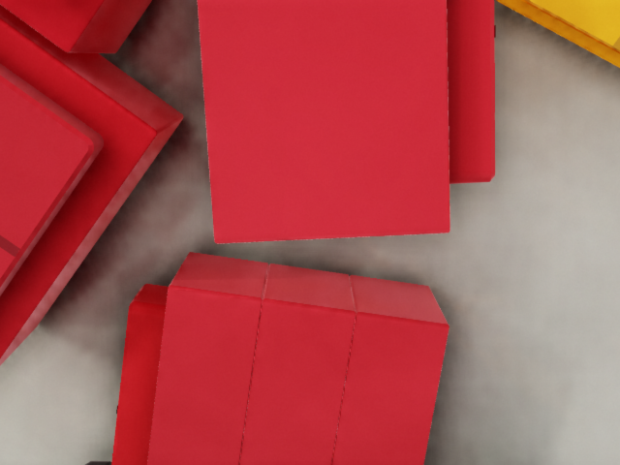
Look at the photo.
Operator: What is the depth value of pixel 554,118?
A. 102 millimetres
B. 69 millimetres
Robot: A
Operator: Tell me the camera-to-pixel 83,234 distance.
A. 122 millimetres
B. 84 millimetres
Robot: B
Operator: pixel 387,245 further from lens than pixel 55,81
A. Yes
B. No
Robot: A
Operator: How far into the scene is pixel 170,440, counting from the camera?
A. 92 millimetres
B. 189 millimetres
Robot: A
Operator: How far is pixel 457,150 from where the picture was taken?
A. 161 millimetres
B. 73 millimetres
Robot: B
